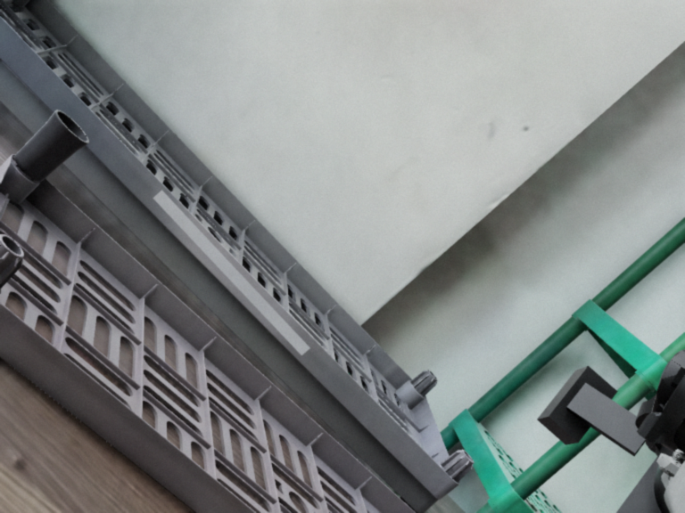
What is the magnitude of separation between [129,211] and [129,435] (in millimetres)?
267

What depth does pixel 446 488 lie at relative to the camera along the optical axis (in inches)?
31.17

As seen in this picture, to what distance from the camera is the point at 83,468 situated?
45.1 centimetres

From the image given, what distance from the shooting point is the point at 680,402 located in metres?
0.462

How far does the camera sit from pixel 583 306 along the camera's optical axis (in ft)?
3.589

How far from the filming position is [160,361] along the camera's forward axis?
2.019ft

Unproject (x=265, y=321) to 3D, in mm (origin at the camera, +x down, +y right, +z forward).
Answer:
(49, -58, 743)

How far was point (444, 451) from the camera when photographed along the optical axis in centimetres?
85.6

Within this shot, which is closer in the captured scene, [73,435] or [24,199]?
[73,435]

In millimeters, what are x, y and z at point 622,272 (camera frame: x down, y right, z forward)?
(18, 309, 1093)

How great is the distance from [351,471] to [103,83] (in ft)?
1.345

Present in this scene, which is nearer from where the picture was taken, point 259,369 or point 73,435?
point 73,435

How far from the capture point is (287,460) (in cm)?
69.4

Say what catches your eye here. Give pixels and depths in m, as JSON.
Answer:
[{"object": "short black tube", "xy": [43, 151], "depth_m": 0.604}, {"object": "green plastic shelf rack", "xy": [505, 482], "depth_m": 0.943}, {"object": "gray perforated shelf panel", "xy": [169, 462], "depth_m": 0.496}]

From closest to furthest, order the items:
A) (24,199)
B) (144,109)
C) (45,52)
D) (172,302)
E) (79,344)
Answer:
(79,344) → (24,199) → (172,302) → (45,52) → (144,109)

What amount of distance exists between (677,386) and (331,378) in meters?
0.341

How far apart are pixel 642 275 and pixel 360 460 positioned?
0.421 meters

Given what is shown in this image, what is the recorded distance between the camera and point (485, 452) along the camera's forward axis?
101.2 centimetres
